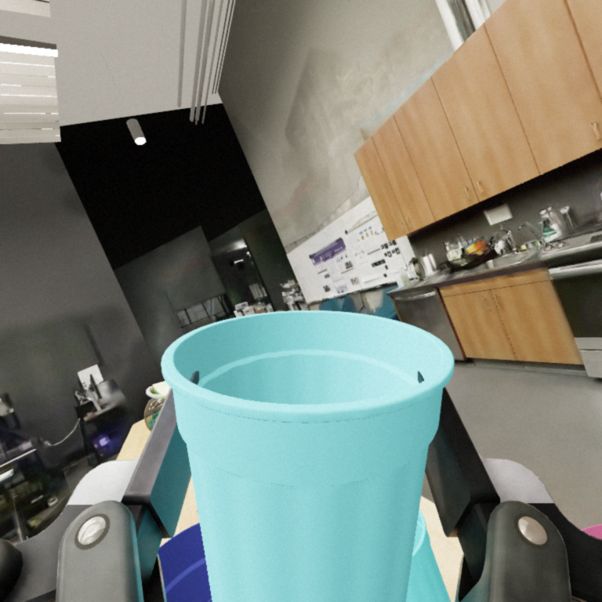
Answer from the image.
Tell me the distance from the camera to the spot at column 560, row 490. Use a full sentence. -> The spot at column 560, row 490 is at a depth of 145.4 centimeters.
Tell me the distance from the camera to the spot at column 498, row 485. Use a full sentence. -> The spot at column 498, row 485 is at a depth of 7.1 centimeters.
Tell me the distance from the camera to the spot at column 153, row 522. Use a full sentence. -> The spot at column 153, row 522 is at a depth of 7.1 centimeters.
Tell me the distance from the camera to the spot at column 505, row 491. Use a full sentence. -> The spot at column 505, row 491 is at a depth of 6.9 centimeters.
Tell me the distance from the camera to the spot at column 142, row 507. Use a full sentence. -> The spot at column 142, row 507 is at a depth of 6.7 centimeters.
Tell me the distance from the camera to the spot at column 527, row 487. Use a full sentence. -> The spot at column 527, row 487 is at a depth of 7.0 centimeters.
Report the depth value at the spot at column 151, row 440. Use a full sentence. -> The distance between the camera and the spot at column 151, row 440 comes out to 7.7 centimeters.
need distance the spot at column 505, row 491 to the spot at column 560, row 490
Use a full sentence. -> The Euclidean distance from the spot at column 505, row 491 to the spot at column 560, row 490 measures 198.0 centimeters.
